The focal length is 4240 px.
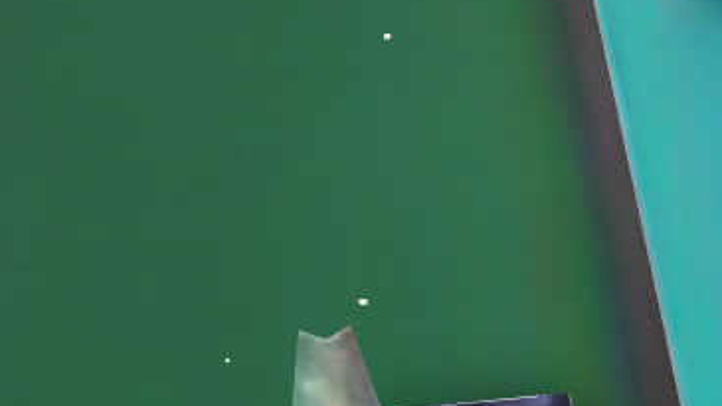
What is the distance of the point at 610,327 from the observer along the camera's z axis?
1013 mm

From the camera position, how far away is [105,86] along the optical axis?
3.518 ft

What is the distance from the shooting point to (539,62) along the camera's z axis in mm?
1073

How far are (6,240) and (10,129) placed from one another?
37mm

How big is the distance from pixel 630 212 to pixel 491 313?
4.7 cm

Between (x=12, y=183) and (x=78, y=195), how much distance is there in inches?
0.67

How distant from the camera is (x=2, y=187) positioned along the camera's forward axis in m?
1.050

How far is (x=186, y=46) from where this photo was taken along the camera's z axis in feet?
3.545

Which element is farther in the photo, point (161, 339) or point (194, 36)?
point (194, 36)

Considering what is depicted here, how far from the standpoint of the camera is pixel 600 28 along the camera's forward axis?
1.078 m

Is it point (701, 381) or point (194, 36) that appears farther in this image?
point (194, 36)

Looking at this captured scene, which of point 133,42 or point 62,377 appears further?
point 133,42

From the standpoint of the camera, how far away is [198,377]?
1007mm

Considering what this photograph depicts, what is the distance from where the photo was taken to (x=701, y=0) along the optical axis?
1077mm

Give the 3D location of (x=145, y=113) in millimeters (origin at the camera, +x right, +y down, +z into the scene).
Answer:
(-54, -22, 1065)

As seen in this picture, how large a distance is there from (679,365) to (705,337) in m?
0.010

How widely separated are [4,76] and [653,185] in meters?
0.169

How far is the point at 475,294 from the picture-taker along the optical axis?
3.351ft

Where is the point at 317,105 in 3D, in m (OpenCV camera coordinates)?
(-0.011, -0.024, 1.065)

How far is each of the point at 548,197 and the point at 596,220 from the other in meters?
0.014

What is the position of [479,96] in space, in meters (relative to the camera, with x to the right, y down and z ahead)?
(0.030, -0.027, 1.066)
